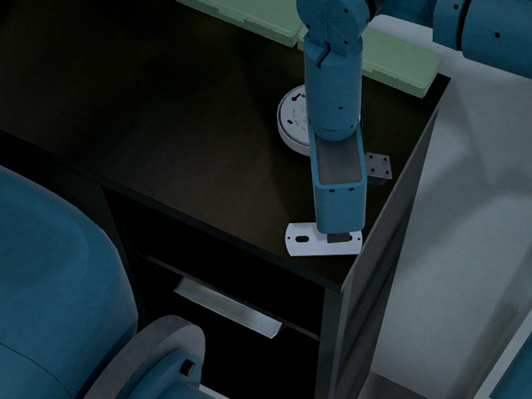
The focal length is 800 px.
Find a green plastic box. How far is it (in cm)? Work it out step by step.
Position in the image: (415, 73)
Endpoints: (386, 84), (404, 41)
Size in the image = √((404 - 386)² + (84 - 41)²) = 47 px
True size ≈ 6.2 cm
Distance from the camera = focal length · true size / size in the image = 800 · 6.2 / 47 = 105.5 cm
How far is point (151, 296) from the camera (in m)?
1.80
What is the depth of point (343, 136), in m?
0.72
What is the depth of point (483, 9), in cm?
55.8
